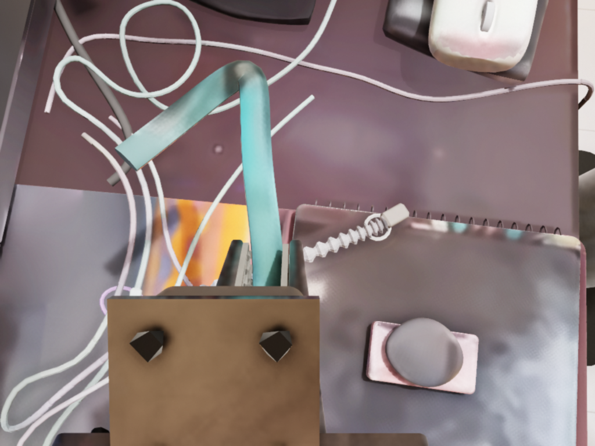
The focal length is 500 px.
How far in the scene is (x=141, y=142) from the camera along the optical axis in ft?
0.59

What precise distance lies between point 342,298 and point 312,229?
0.150 ft

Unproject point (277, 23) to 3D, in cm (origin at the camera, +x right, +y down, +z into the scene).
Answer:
(-1.4, -13.9, 35.1)

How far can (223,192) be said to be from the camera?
0.33 meters

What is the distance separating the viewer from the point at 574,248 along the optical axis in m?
0.31

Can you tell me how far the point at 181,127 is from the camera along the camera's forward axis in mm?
187

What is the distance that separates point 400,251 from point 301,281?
17.2 centimetres

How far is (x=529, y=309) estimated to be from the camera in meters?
0.30

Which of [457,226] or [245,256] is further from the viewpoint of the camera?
[457,226]

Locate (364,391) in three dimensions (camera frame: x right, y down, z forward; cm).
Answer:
(3.9, 9.9, 29.6)

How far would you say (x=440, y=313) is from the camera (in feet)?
1.00

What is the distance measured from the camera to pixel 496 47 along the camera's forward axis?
0.984 feet

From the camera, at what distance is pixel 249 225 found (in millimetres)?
178

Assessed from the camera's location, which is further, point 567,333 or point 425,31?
point 425,31

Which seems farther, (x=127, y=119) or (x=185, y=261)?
(x=127, y=119)

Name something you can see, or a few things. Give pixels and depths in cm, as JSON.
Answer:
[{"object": "turquoise strap", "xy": [269, 240], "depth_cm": 17.8}, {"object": "ribbed white strip", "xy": [394, 217], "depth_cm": 30.4}, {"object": "thin cable", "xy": [201, 228], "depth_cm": 31.7}, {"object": "pinkish cable", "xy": [566, 81], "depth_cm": 34.0}, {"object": "pale green cable", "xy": [122, 38], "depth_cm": 33.9}]
